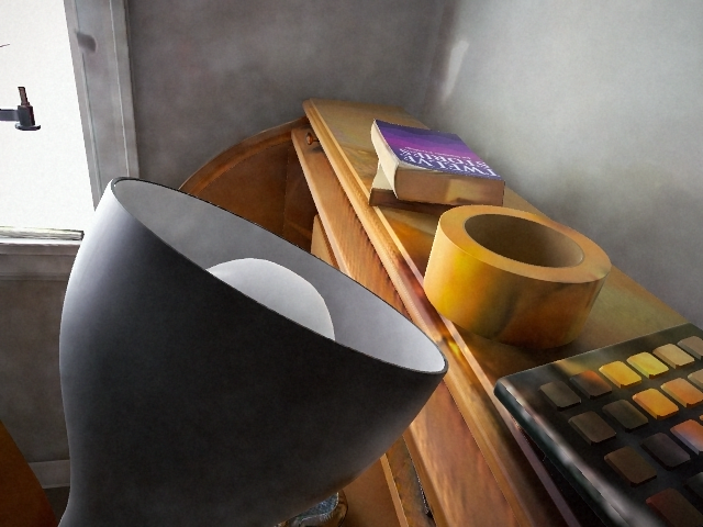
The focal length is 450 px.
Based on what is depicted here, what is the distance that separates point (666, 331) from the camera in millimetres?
252

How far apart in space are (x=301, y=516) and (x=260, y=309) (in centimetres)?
53.4

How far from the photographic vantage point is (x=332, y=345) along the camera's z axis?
0.103 meters

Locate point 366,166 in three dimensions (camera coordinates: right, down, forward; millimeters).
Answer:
(18, -118, 548)

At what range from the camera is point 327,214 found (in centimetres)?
54.2

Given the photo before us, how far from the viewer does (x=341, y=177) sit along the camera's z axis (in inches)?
21.07

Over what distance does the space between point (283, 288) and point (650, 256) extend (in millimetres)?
425

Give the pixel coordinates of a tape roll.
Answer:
[510,268]

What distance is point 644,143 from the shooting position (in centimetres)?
44.5

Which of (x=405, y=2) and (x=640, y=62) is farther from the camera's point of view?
(x=405, y=2)

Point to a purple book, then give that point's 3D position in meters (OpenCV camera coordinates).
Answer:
(426, 156), at (0.074, -0.106, 0.446)

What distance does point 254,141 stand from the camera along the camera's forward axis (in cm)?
86.3

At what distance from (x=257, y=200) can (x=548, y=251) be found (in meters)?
0.694

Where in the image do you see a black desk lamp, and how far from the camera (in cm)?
(281, 349), 10.1 cm

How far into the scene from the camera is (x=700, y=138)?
39.2cm

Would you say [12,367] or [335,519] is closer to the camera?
[335,519]

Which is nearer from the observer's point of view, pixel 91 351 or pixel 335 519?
pixel 91 351

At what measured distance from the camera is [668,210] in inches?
16.52

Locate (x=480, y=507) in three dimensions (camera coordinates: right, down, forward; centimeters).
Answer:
(6.6, 12.5, 23.0)

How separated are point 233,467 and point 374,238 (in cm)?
30.6
